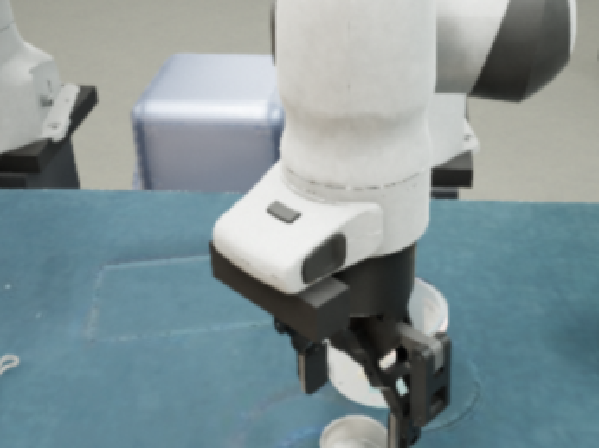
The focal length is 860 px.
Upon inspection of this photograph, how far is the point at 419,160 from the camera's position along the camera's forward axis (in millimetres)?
471

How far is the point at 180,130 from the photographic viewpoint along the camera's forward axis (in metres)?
1.107

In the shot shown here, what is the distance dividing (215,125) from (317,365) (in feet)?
1.768

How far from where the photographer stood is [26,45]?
41.40 inches

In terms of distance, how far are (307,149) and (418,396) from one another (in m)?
0.173

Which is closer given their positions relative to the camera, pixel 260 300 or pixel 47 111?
pixel 260 300

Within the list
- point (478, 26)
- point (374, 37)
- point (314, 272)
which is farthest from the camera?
point (478, 26)

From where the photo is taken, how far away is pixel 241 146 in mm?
1108

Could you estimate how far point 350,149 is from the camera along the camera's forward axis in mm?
453

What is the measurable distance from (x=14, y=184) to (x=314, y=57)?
0.684 m

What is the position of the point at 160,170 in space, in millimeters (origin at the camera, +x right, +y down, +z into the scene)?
(-183, -71, 1143)

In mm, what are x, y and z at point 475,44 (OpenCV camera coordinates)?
(103, -105, 494)

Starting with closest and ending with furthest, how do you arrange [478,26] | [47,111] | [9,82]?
[478,26] < [9,82] < [47,111]

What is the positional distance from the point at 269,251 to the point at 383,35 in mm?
127

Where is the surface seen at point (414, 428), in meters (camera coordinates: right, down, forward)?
(0.075, 0.133, 0.565)

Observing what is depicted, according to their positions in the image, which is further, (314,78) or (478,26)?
(478,26)

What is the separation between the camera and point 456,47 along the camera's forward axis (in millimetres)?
497

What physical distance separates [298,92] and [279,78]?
20 millimetres

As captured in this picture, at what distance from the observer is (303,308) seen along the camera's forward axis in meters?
0.460

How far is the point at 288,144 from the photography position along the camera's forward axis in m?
0.479

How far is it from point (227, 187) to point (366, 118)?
71.7cm

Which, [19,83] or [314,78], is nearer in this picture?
[314,78]

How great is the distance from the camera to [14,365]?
731 mm
